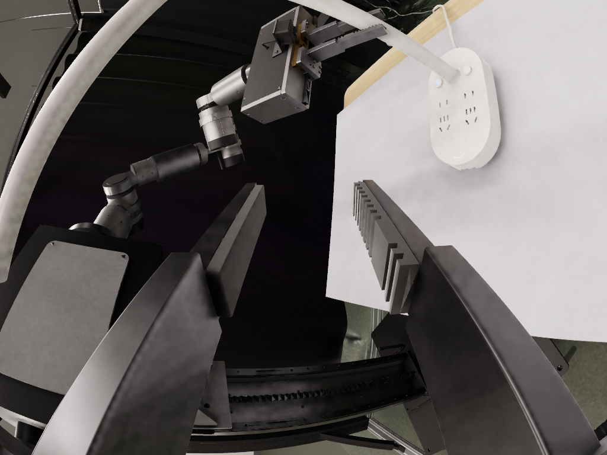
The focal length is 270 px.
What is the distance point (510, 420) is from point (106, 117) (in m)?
1.403

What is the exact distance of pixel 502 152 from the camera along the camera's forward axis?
26.5 cm

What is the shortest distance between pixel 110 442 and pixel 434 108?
1.344 ft

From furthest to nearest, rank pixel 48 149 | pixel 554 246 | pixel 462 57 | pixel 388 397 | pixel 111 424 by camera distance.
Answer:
pixel 388 397 > pixel 462 57 > pixel 554 246 > pixel 48 149 > pixel 111 424

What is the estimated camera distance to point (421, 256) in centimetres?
4.7

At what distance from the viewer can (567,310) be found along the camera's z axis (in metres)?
0.166

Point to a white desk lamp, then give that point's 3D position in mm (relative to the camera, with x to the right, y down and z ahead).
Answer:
(460, 146), at (192, -99, 279)

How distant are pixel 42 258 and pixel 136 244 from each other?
0.496 feet

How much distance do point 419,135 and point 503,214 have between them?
0.213m

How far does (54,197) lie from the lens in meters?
0.800

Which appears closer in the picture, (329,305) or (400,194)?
(400,194)

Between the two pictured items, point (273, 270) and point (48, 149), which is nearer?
point (48, 149)

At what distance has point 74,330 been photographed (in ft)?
0.658

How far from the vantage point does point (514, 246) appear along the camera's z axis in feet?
0.797

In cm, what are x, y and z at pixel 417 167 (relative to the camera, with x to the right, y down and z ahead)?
(19.1, -10.1, 41.6)

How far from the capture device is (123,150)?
3.129 feet

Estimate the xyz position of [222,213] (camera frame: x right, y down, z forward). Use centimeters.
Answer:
(-2.2, -0.4, 6.9)

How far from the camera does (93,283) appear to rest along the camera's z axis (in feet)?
0.848
